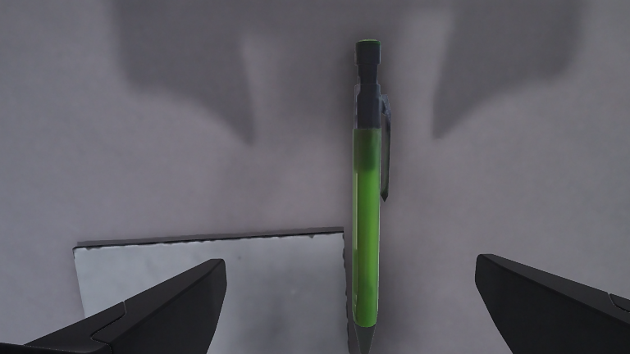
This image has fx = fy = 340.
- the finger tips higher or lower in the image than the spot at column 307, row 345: higher
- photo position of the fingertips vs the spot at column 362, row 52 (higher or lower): lower
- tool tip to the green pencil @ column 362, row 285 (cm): 5
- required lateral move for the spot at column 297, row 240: left
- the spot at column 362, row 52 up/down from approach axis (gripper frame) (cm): up by 7
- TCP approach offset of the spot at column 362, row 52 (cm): 5
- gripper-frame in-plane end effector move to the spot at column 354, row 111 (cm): right by 1 and up by 5
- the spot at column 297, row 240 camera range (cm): 16
